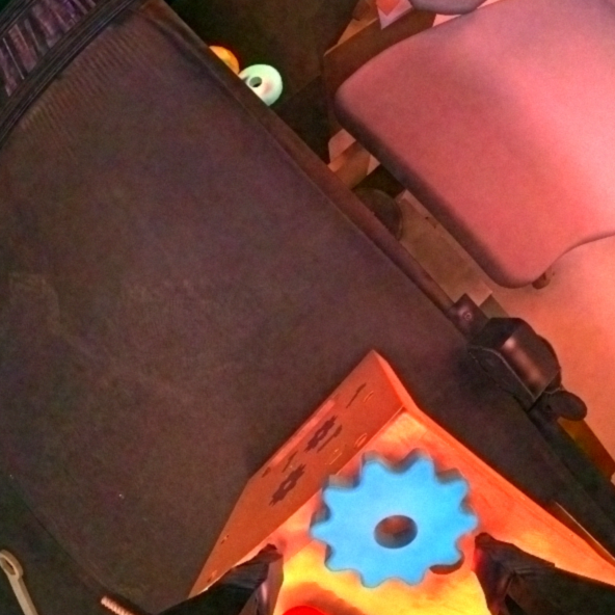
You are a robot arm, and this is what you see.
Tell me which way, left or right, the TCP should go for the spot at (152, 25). left
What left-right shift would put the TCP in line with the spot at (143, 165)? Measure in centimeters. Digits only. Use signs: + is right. -15.8
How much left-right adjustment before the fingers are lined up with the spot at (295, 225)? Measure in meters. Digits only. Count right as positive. -0.044
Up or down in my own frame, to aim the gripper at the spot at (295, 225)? up
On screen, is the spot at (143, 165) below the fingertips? no
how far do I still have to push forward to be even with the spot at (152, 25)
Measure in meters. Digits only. 0.176
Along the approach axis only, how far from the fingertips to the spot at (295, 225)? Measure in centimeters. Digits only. 14.9
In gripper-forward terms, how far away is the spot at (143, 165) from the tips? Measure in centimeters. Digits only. 15.6
